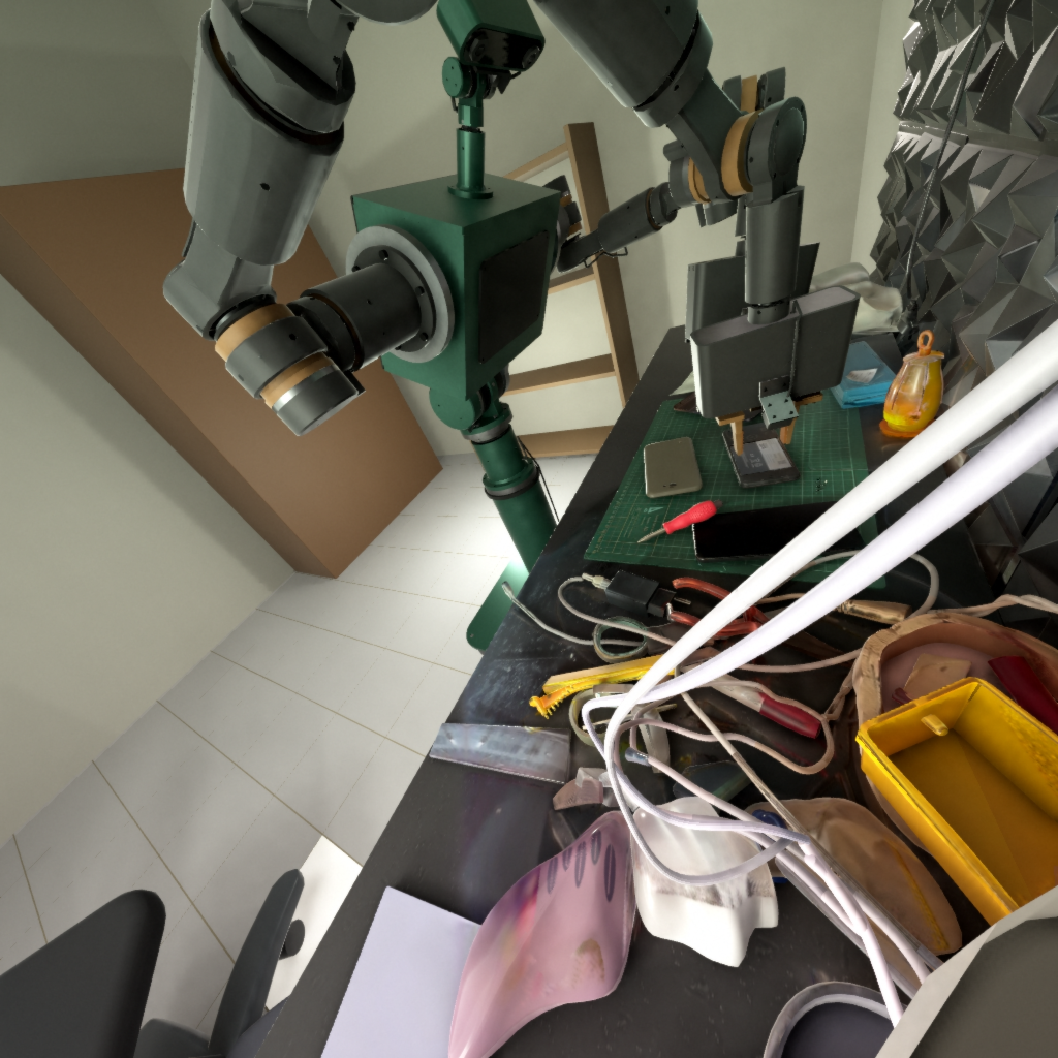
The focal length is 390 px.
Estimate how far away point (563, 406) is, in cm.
234.7
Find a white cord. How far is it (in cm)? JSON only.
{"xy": [987, 466], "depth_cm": 2.5}
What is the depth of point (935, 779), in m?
0.21
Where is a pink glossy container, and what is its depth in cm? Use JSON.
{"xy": [589, 914], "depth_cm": 21.4}
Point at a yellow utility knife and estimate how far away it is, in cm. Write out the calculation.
Pixel: (560, 686)
Edge pixels: (531, 705), (638, 659)
Apparent size = sqrt((638 - 531)^2 + (705 - 659)^2) = 116 px
Actual size: about 11.2 cm
Distance = focal length * actual size / apparent size = 390 * 11.2 / 116 = 37.7 cm
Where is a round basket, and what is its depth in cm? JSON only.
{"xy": [868, 673], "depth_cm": 26.3}
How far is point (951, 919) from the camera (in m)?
0.19
